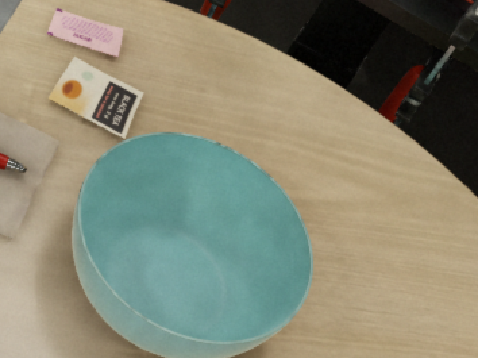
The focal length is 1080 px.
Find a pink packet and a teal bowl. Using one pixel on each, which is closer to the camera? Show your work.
Pink packet: pixel (110, 43), depth ~ 91.3 cm
Teal bowl: pixel (208, 262), depth ~ 80.0 cm
Comparison: 80.0 < 91.3
Closer: teal bowl
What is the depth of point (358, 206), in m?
0.887
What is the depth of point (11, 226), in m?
0.769
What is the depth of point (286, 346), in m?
0.778
